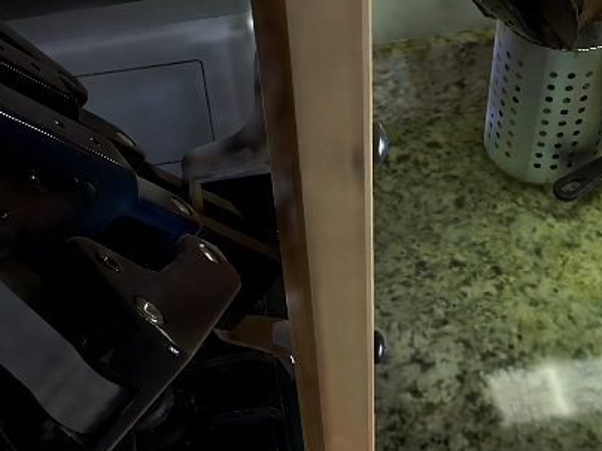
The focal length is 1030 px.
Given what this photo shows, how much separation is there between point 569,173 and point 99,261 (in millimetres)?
906

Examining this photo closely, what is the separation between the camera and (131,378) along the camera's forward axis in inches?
5.42

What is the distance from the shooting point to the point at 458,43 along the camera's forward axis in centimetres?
102.5

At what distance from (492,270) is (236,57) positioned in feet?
1.080

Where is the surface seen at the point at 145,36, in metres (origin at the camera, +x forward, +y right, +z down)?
(0.794, -0.121, -0.147)

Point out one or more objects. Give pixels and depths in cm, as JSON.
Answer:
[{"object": "metal utensil holder", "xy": [543, 164], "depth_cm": 100.5}, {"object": "gas stove", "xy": [230, 362], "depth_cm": 89.7}, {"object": "cupboard door", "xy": [297, 26], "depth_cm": 15.3}]

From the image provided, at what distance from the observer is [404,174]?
3.449ft

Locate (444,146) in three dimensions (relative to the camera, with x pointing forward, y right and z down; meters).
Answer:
(1.072, 0.149, -0.082)

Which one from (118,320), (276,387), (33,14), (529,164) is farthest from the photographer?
(529,164)

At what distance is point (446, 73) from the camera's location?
1053mm

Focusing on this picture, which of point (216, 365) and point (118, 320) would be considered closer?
point (118, 320)

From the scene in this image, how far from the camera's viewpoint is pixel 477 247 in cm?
98.7

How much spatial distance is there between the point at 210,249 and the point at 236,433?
0.736 metres

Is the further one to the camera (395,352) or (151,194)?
(395,352)

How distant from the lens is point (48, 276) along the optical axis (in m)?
0.143

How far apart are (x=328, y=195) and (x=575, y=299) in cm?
80.2

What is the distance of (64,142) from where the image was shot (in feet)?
0.543

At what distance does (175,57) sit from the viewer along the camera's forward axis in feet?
2.650
